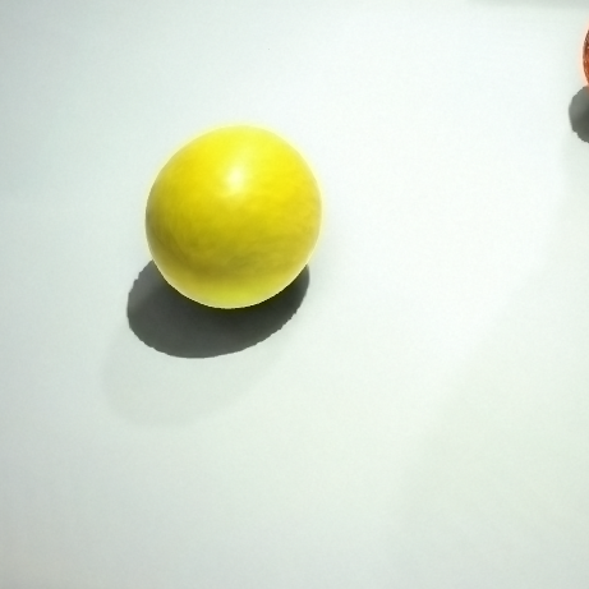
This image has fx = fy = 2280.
**Camera-wise, the spot at pixel <256, 13> or the spot at pixel <303, 216>, which is closer?**
The spot at pixel <303, 216>.

**Give an estimate of the distance between the yellow lemon at pixel <260, 198> and the spot at pixel <303, 216>. Measure in mm.**
18 mm.

**If I'm looking through this camera, how far away is the yellow lemon at pixel <260, 198>, in mm?**
686 mm.

**I'm checking: the spot at pixel <354, 472> further than 1000 mm from the camera?**
No.

**please estimate depth for the spot at pixel <114, 215>
Measure in mm.**
762 mm.

**i need the depth for the spot at pixel <267, 524>
Measure in mm.**
648 mm.

**how far the spot at pixel <431, 529> from the spot at pixel <493, 83>
Measure in mm.**
215 mm.

